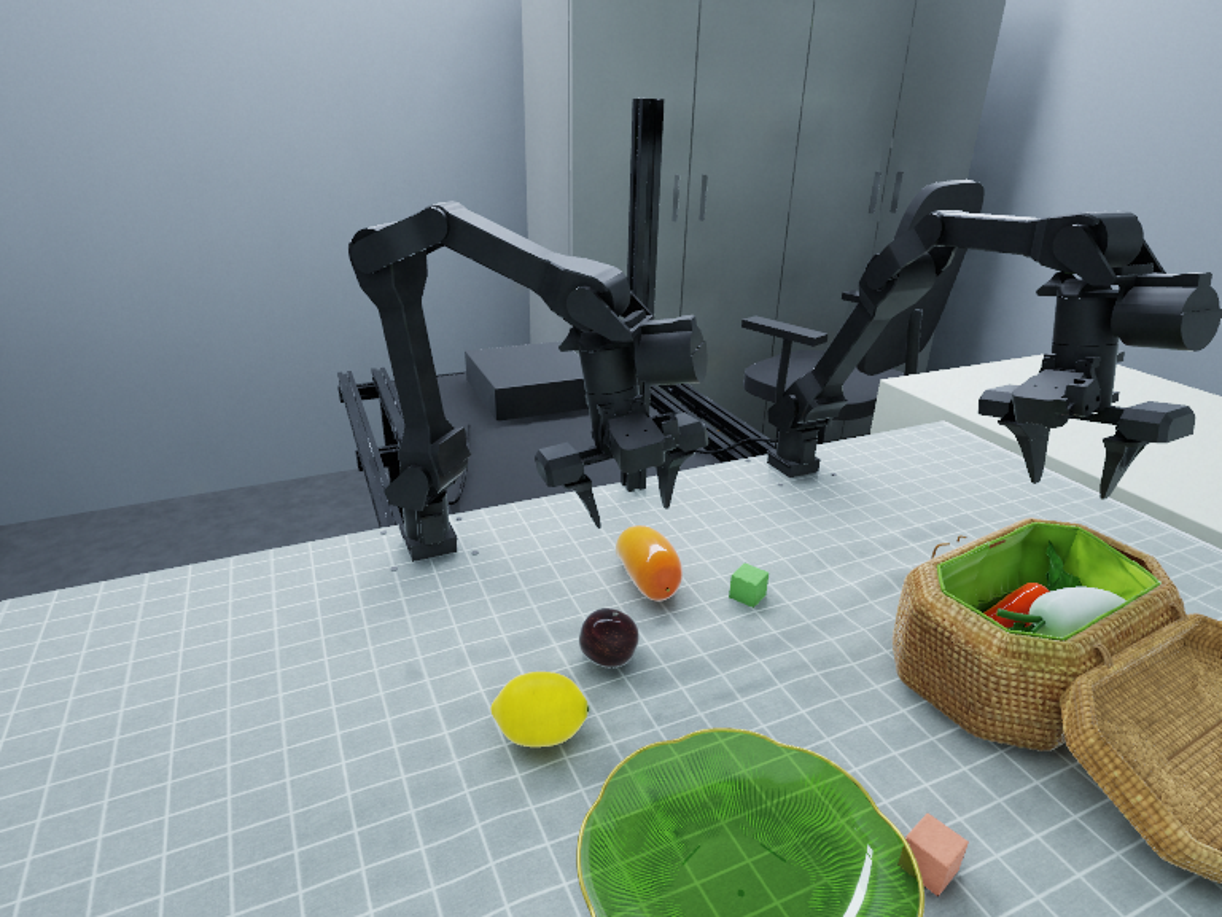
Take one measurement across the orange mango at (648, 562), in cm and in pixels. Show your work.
Real size ≈ 6.4 cm
Edge pixels: (628, 575), (673, 547)
Size in pixels = √((673 - 628)² + (575 - 547)²) = 53 px
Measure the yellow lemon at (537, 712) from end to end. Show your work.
Real size ≈ 7.4 cm
Edge pixels: (510, 740), (570, 679)
Size in pixels = √((570 - 510)² + (740 - 679)²) = 86 px
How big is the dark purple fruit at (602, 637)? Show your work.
Real size ≈ 6.2 cm
Edge pixels: (579, 637), (639, 637)
Size in pixels = 639 - 579 = 60 px
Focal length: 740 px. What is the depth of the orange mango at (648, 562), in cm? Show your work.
Depth = focal length · real size / size in pixels = 740 · 6.4 / 53 = 89.4 cm
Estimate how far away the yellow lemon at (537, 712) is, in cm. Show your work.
Depth = focal length · real size / size in pixels = 740 · 7.4 / 86 = 63.7 cm
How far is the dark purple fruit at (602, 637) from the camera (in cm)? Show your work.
Depth = focal length · real size / size in pixels = 740 · 6.2 / 60 = 76.5 cm
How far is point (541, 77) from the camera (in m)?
2.29
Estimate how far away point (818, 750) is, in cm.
68.7
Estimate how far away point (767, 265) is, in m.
2.59
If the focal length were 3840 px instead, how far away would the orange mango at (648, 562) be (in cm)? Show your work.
Depth = focal length · real size / size in pixels = 3840 · 6.4 / 53 = 463.7 cm
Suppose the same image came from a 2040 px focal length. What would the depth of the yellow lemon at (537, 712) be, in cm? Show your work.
Depth = focal length · real size / size in pixels = 2040 · 7.4 / 86 = 175.5 cm
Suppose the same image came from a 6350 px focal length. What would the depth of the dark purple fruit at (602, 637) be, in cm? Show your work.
Depth = focal length · real size / size in pixels = 6350 · 6.2 / 60 = 656.2 cm
